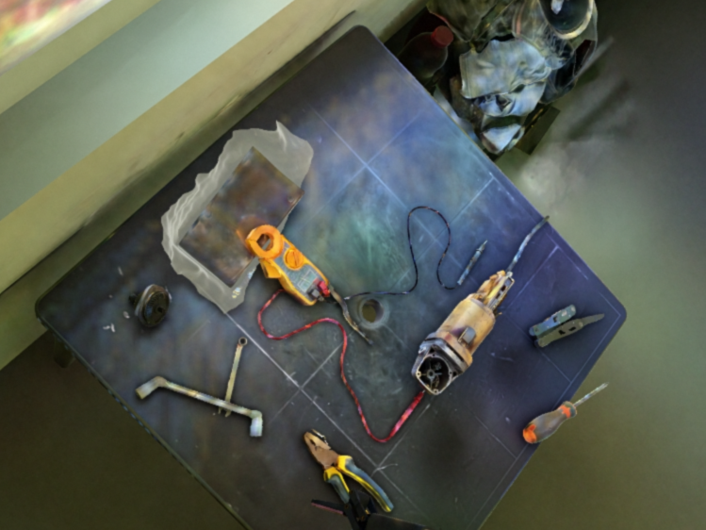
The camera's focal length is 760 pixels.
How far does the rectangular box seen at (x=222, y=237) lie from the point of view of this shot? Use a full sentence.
The camera's distance to the rectangular box seen at (x=222, y=237) comes out to 1.16 m.
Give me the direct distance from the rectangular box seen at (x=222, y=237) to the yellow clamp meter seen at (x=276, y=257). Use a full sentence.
A string stretched from the rectangular box seen at (x=222, y=237) to the yellow clamp meter seen at (x=276, y=257) would measure 0.09 m.
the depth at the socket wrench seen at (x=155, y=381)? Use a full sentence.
From the viewpoint of this photo, the socket wrench seen at (x=155, y=381) is 1.12 m away.
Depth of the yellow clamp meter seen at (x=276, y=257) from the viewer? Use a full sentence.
Seen from the camera, the yellow clamp meter seen at (x=276, y=257) lies at a depth of 1.19 m.
